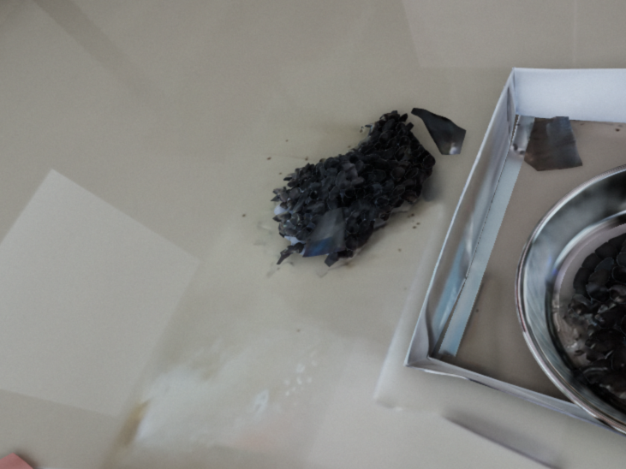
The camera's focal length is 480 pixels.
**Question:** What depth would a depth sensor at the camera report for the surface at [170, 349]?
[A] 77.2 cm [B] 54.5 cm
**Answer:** B

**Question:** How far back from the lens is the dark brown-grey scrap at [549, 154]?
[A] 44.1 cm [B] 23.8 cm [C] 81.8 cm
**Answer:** A

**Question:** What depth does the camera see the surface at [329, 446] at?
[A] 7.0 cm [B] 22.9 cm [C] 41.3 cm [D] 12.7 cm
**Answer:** C

